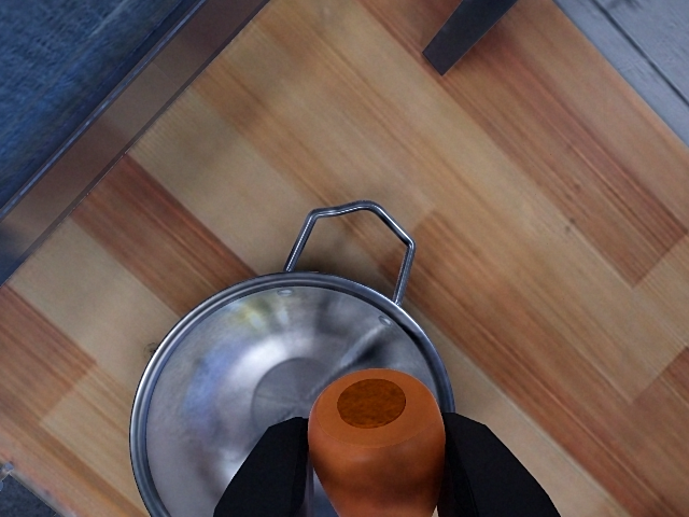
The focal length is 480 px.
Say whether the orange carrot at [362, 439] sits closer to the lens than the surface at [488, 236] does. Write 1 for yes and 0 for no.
1
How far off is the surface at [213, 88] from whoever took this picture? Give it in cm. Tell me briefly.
The surface at [213, 88] sits about 16.2 centimetres away.
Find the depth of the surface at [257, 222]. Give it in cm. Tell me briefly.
I'd say 16.7 centimetres.
